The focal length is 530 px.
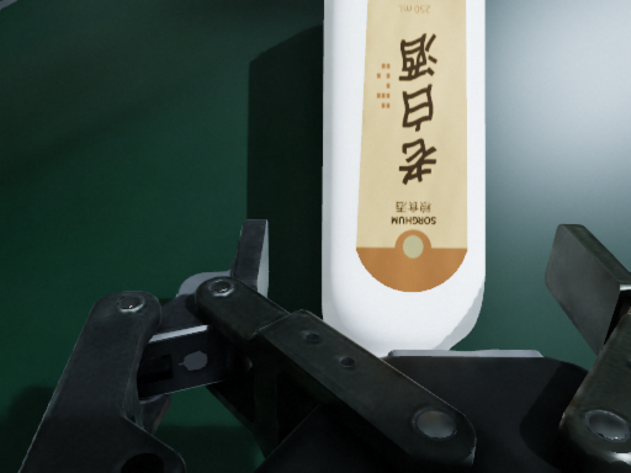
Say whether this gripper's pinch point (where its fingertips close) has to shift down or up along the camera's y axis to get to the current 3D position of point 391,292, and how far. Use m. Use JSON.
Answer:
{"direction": "down", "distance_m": 0.020}

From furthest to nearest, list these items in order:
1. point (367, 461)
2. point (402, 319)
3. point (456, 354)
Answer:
point (402, 319) > point (456, 354) > point (367, 461)

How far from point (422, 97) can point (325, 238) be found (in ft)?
0.181

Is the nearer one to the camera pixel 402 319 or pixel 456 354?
pixel 456 354

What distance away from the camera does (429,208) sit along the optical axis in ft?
0.557

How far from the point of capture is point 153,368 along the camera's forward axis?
0.369ft

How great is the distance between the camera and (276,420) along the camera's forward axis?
10.1cm

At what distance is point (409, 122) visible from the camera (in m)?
0.170

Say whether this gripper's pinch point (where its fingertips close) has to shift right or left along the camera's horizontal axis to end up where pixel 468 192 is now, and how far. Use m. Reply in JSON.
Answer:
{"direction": "right", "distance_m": 0.021}

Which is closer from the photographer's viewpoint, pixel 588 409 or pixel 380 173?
pixel 588 409

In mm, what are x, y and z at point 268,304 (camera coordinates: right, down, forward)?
(-10, 14, 110)

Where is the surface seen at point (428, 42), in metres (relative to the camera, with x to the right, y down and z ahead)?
(0.036, -0.063, 0.171)

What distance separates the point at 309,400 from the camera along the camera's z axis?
10.6 cm

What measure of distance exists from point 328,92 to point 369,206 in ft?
0.136

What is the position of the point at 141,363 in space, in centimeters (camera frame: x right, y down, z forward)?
(-3.6, 2.7, 11.1)

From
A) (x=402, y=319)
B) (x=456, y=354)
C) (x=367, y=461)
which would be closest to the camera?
(x=367, y=461)

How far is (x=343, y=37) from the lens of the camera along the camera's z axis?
6.83 inches

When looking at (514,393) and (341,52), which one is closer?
(514,393)

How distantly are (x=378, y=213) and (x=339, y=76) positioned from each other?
0.154 ft

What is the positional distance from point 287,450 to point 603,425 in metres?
0.046

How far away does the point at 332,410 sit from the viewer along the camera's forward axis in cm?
8.5

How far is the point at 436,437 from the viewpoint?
0.074 metres

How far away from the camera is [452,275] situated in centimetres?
16.9

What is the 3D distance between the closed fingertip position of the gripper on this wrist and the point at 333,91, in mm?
51

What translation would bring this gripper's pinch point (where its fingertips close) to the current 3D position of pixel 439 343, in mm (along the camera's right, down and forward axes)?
(12, 37, 0)

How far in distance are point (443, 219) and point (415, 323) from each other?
34mm

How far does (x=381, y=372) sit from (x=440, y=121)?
107 millimetres
